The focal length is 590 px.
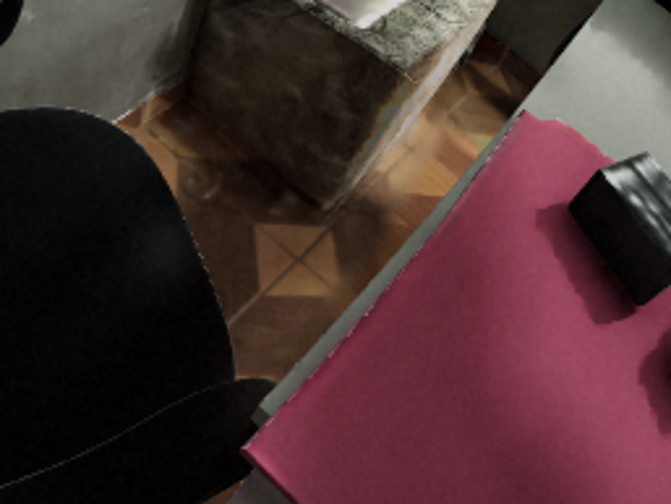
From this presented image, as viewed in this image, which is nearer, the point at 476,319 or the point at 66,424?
the point at 476,319

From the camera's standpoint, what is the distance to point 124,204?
0.635 metres

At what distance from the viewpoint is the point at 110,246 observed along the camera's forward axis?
0.608m

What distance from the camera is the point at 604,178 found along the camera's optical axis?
265 millimetres

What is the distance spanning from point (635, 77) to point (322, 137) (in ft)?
2.341

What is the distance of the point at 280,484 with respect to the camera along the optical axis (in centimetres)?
18.3

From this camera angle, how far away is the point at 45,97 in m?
0.891

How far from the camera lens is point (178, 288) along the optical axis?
608 millimetres

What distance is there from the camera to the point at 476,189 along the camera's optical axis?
0.282m

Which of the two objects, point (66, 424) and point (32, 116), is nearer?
point (66, 424)

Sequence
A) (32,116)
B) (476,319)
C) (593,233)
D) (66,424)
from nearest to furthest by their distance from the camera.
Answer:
(476,319) < (593,233) < (66,424) < (32,116)

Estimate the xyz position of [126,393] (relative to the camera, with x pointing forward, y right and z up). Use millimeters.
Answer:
(538, -202, -139)

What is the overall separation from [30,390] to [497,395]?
46.8cm

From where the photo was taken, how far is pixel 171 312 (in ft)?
1.943

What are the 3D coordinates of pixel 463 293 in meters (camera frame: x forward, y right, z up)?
(0.245, 0.054, -0.018)

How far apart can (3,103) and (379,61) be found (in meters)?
0.608

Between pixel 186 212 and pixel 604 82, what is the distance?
2.951 feet
